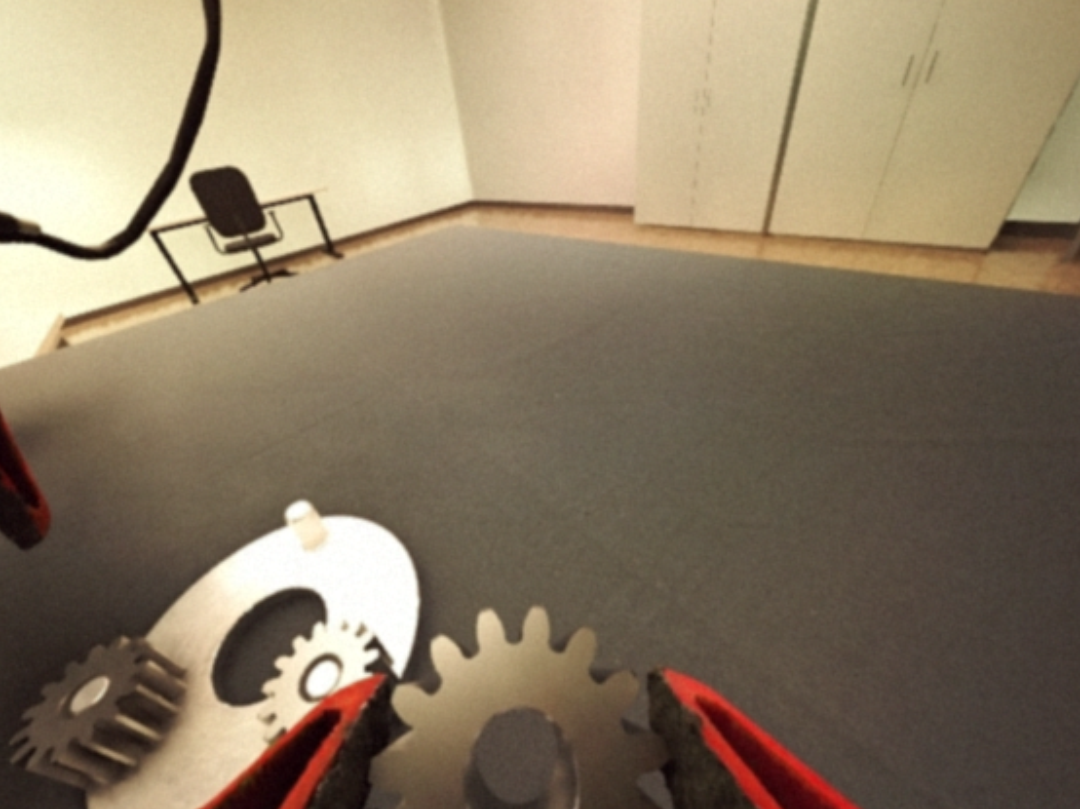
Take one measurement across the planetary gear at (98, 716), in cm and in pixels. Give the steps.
Physical size ≈ 4.3 cm
Edge pixels: (62, 680), (140, 758)
Apparent size = √((140 - 62)² + (758 - 680)²) = 110 px
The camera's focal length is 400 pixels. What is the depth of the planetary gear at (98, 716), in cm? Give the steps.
Distance from the camera = focal length · physical size / apparent size = 400 · 4.3 / 110 = 15.6 cm
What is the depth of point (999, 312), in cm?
32.3
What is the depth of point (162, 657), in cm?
16.6
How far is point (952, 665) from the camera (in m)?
0.146
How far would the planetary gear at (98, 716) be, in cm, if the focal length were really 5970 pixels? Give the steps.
Distance from the camera = focal length · physical size / apparent size = 5970 · 4.3 / 110 = 233.4 cm
